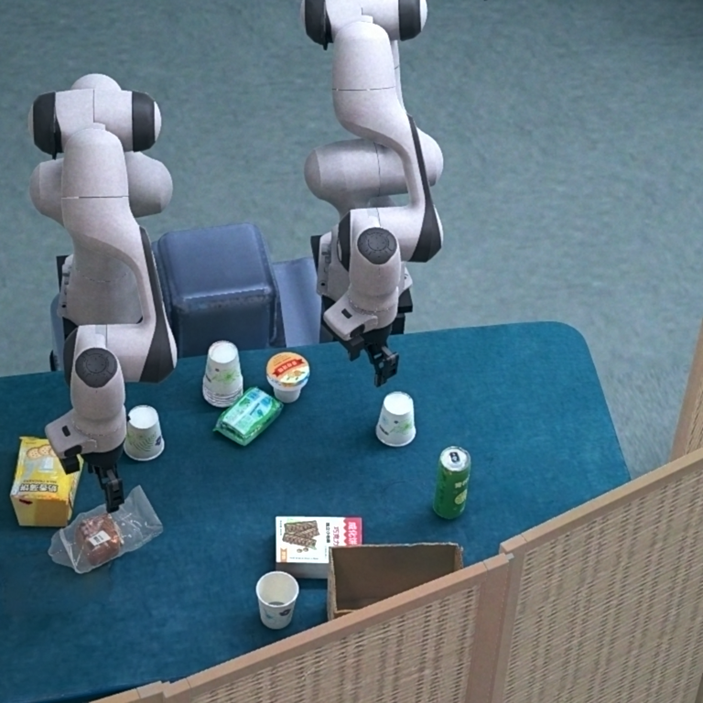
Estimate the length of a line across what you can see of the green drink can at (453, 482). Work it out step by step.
Actual size ≈ 5.6 cm
Opposite edges: (436, 480), (467, 485)
Size in pixels = √((467 - 436)² + (485 - 480)²) = 31 px
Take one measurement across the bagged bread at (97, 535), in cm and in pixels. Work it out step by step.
Actual size ≈ 19.6 cm
Opposite edges: (52, 558), (152, 509)
Size in pixels = √((152 - 52)² + (558 - 509)²) = 111 px
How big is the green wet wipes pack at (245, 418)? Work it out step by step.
Actual size ≈ 11.7 cm
Opposite edges: (227, 437), (270, 394)
Size in pixels = √((270 - 227)² + (437 - 394)²) = 61 px
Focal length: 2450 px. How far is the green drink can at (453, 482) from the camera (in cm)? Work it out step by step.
Depth = focal length × actual size / size in pixels = 2450 × 5.6 / 31 = 442.6 cm
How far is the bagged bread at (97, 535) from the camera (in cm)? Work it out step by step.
Depth = focal length × actual size / size in pixels = 2450 × 19.6 / 111 = 432.6 cm
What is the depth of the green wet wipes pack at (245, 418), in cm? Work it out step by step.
Depth = focal length × actual size / size in pixels = 2450 × 11.7 / 61 = 469.9 cm
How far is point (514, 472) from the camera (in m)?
4.489
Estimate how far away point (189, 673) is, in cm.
417.5
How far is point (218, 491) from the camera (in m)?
4.429
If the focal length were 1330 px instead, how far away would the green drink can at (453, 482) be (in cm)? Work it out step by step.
Depth = focal length × actual size / size in pixels = 1330 × 5.6 / 31 = 240.3 cm
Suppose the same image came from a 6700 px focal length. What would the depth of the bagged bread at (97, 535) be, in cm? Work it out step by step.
Depth = focal length × actual size / size in pixels = 6700 × 19.6 / 111 = 1183.1 cm
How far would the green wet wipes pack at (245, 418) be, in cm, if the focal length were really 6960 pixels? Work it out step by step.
Depth = focal length × actual size / size in pixels = 6960 × 11.7 / 61 = 1335.0 cm
